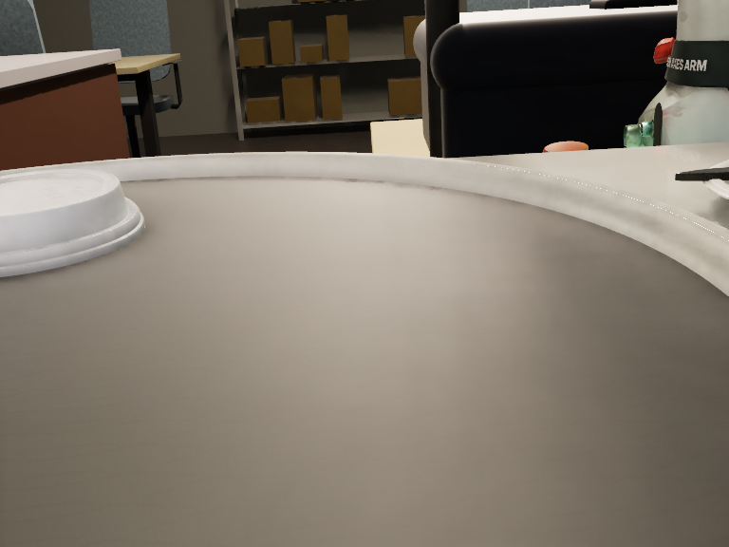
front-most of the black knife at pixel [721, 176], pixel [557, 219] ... pixel [557, 219]
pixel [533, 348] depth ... 20.0 cm
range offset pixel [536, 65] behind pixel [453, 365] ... 66.3 cm
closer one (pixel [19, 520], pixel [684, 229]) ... pixel [19, 520]
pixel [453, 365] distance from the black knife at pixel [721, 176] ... 25.3 cm
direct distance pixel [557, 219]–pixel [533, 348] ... 11.9 cm
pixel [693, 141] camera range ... 68.4 cm
